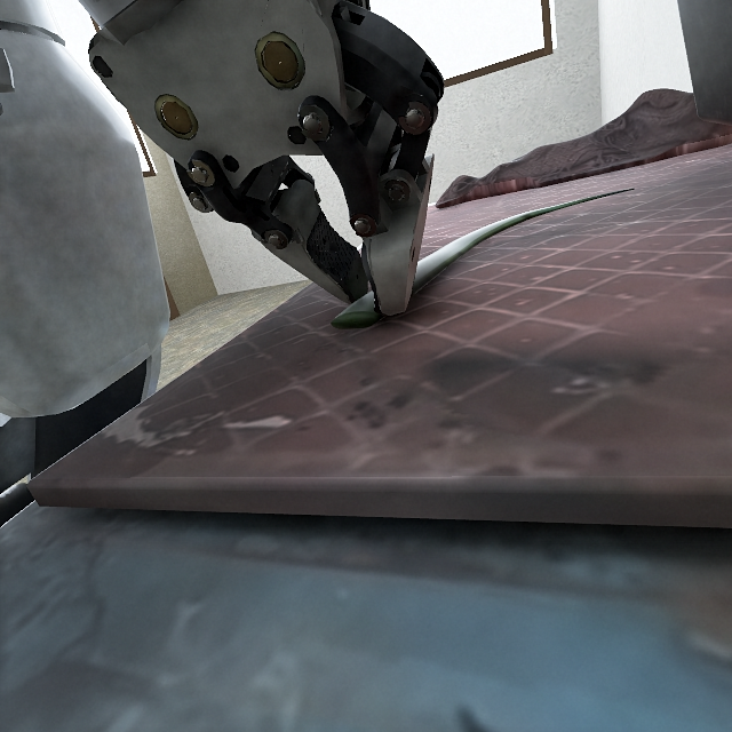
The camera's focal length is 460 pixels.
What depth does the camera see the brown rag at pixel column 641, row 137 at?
425 mm
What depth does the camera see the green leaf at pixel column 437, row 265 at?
217 mm
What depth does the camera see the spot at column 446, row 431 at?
94 mm
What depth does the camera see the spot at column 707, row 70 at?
280 mm
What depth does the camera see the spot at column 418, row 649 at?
71 mm
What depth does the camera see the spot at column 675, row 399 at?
85 mm
